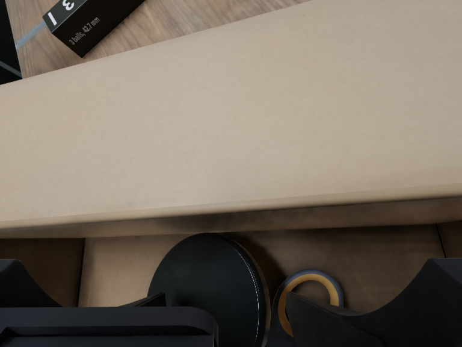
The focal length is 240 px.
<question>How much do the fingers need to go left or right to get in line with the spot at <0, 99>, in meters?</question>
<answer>Best guess: 0.145 m left.</answer>
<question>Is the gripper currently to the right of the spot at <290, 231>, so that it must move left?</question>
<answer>no</answer>
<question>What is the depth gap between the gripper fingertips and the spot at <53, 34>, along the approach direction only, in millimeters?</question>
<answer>238 mm from the fingertips.</answer>
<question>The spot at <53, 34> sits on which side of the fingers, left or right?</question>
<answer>Left, as far as I can tell.</answer>
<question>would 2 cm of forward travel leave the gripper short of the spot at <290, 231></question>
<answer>yes</answer>
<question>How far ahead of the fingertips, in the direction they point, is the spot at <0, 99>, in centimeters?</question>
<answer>Estimated 5.7 cm.</answer>
